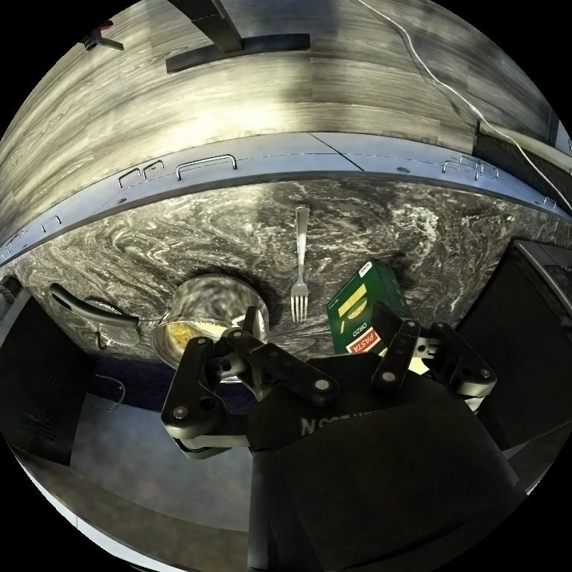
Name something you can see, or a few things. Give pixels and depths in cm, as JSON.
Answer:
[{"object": "cupboard door", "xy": [345, 144], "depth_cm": 47.4}, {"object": "fork", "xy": [302, 219], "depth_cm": 24.7}]

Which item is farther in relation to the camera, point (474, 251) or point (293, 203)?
point (474, 251)

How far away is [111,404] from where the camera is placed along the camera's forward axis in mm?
573

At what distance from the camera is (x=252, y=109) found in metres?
0.763

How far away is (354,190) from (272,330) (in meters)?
0.280

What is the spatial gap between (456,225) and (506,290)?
202 mm

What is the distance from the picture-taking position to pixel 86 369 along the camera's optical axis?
49.5 centimetres

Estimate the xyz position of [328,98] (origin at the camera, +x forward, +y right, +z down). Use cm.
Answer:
(73.1, 19.3, -84.4)

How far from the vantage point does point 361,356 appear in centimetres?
9.5

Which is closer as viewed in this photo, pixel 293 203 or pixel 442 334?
pixel 442 334

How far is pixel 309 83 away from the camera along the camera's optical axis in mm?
681

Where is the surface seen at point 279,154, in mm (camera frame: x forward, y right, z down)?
(381, -12, -258)

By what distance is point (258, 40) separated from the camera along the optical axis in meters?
0.483

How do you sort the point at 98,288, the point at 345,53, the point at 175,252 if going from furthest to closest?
the point at 345,53, the point at 98,288, the point at 175,252

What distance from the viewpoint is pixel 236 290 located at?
279 millimetres

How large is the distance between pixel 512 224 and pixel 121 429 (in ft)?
3.945

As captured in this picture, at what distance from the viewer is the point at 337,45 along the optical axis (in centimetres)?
52.9

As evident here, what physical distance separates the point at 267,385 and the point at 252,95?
3.590 feet
